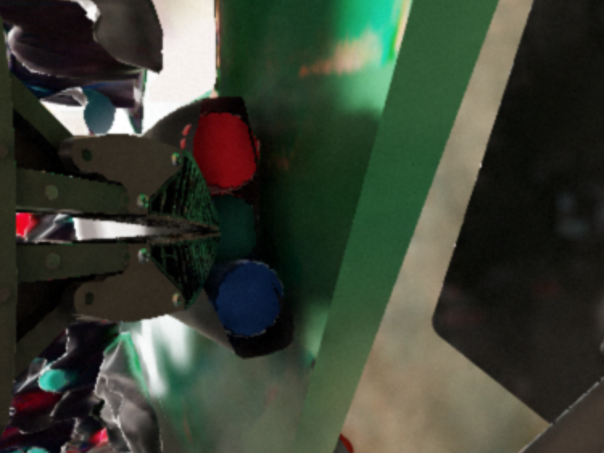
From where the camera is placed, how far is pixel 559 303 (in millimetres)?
527

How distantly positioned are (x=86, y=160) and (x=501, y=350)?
2.161 feet

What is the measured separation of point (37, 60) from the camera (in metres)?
0.315

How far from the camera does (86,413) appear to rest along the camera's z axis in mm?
745

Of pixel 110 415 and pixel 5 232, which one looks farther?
pixel 110 415

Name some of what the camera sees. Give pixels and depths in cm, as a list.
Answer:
- blue cylinder (234,305): 19.8 cm

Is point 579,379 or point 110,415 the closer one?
point 579,379

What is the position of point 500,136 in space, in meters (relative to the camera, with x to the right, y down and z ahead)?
(0.285, -0.127, 0.571)

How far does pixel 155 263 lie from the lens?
13.9 cm

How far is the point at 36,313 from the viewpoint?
4.18 inches

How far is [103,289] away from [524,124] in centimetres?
57.2

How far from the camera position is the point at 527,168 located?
0.543m

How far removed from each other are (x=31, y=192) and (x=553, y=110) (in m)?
0.574

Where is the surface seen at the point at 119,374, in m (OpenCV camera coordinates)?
(-0.240, 0.202, 0.581)

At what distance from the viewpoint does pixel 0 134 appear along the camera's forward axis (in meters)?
0.075

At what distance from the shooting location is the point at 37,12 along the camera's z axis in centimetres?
29.0

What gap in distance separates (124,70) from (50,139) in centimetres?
26.7

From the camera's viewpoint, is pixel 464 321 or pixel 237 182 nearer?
pixel 237 182
